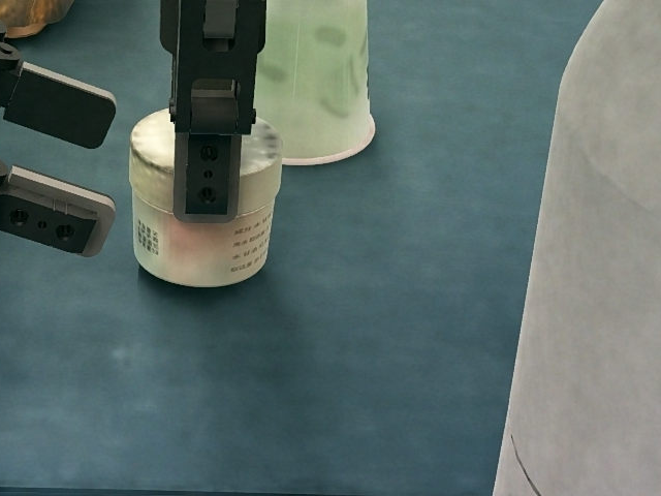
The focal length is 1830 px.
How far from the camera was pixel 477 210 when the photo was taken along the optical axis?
72.7 centimetres

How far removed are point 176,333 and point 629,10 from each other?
0.36 metres

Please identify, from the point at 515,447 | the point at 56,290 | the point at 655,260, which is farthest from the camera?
the point at 56,290

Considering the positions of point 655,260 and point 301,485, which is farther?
point 301,485

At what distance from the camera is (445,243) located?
0.70 meters

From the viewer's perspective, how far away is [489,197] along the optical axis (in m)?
0.74

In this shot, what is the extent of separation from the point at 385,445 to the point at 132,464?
82 millimetres

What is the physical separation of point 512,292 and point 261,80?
140 mm

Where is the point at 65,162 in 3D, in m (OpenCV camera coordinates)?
(-0.106, -0.034, 0.734)

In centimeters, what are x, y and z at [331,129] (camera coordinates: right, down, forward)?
(0.0, -4.8, 74.7)

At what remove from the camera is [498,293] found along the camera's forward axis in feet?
2.21

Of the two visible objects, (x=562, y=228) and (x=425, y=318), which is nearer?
(x=562, y=228)

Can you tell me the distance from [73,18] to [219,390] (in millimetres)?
298

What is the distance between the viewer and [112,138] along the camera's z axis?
754 millimetres

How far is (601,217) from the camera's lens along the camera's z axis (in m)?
0.29

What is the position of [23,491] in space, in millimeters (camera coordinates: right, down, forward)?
(-94, 74, 559)

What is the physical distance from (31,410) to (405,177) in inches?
8.49

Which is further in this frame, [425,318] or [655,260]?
[425,318]

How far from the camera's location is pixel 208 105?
0.58 metres

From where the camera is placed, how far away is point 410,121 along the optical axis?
0.79 metres

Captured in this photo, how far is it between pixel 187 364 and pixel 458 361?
9.4cm

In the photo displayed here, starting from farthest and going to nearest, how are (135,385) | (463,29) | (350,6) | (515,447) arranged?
(463,29) > (350,6) > (135,385) > (515,447)

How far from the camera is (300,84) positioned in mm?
733
